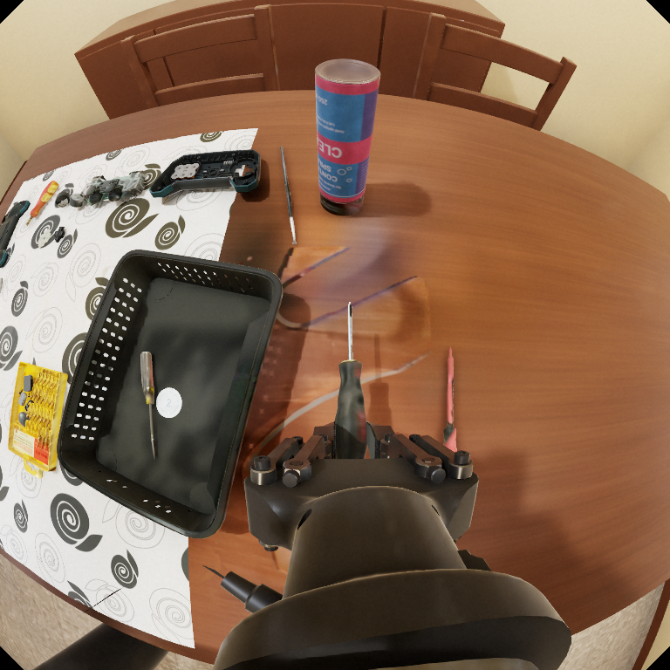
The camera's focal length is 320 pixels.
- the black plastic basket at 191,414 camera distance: 282 mm.
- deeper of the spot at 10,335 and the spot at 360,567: The spot at 10,335.
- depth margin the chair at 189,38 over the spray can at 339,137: 216 mm.
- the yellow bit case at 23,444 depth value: 255 mm.
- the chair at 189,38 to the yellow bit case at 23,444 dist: 884 mm.
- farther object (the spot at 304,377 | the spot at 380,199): The spot at 380,199.
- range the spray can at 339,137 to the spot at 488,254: 226 mm.
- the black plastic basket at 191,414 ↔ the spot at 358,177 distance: 292 mm.
